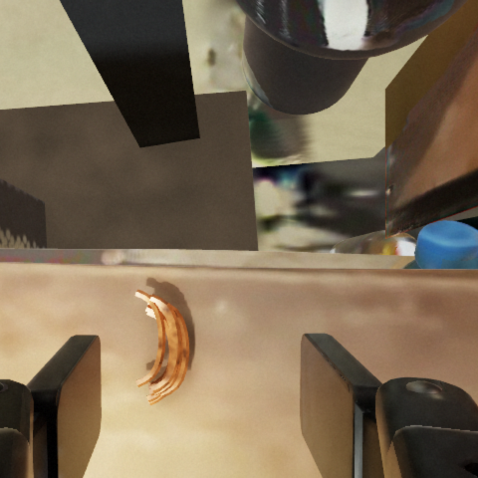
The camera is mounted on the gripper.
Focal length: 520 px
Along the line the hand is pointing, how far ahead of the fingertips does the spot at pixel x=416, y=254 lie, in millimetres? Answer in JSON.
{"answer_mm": 325}
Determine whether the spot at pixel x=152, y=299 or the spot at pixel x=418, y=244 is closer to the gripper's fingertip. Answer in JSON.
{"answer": "spot at pixel x=152, y=299"}
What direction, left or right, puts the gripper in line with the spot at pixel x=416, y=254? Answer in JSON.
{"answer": "right"}
